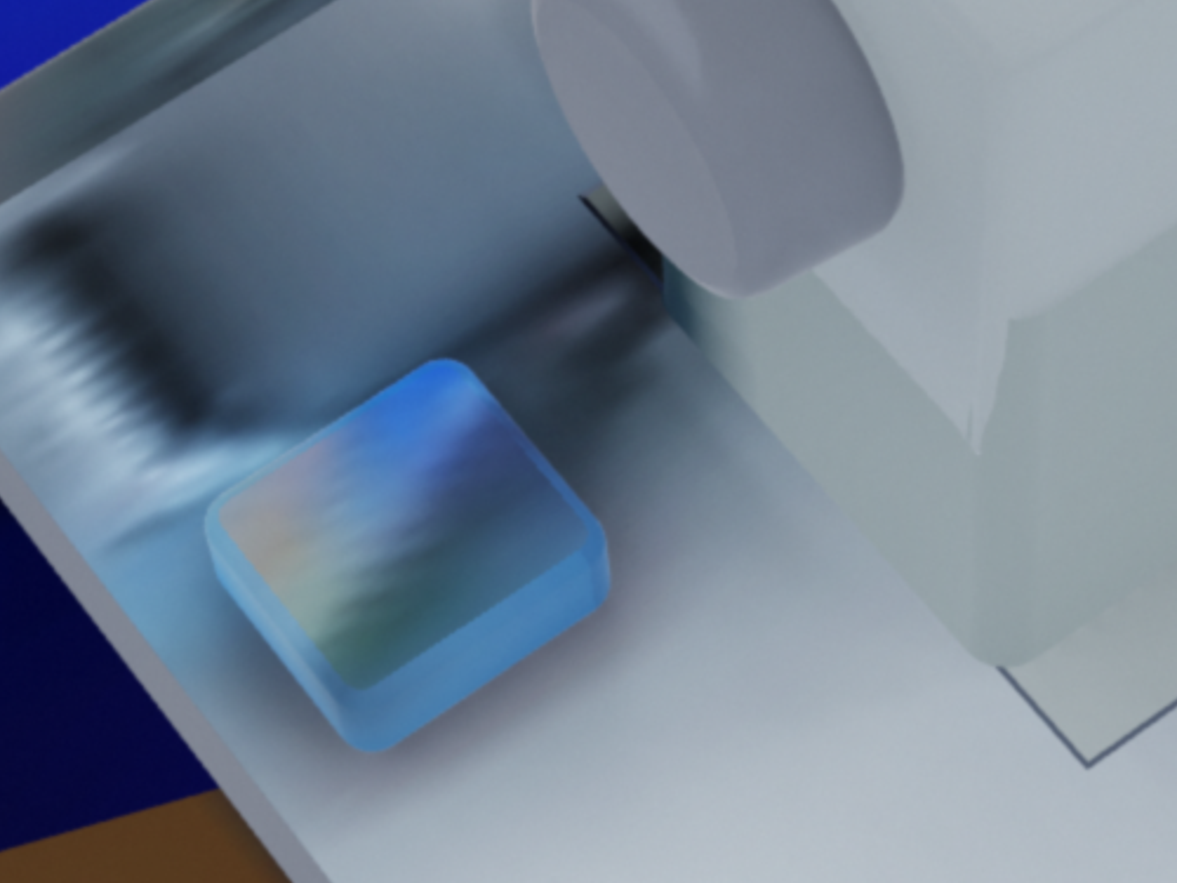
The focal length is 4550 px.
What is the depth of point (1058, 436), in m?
0.881
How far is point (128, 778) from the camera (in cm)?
144.8
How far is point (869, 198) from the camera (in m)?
0.821
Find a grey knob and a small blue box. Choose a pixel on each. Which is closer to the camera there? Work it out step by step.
Grey knob: at (690, 147), depth ≈ 80.9 cm
Small blue box: at (337, 566), depth ≈ 95.3 cm
Compare the depths: 80.9 < 95.3
Closer: grey knob
